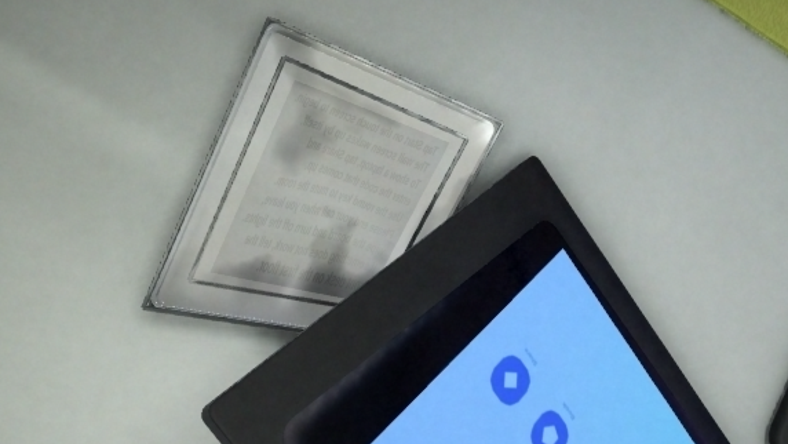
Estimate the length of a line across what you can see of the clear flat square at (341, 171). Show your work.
Physical size ≈ 13.3 cm
Edges: (272, 329), (386, 69)
Size in pixels = sqrt((386 - 272)^2 + (329 - 69)^2) = 284 px
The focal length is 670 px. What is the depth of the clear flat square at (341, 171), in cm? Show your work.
Distance from the camera = focal length * physical size / size in pixels = 670 * 13.3 / 284 = 31.4 cm
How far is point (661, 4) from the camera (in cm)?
34.5
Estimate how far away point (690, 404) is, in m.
0.34
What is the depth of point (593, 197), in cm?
34.5
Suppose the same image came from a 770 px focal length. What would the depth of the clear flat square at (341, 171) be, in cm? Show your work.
Distance from the camera = focal length * physical size / size in pixels = 770 * 13.3 / 284 = 36.1 cm
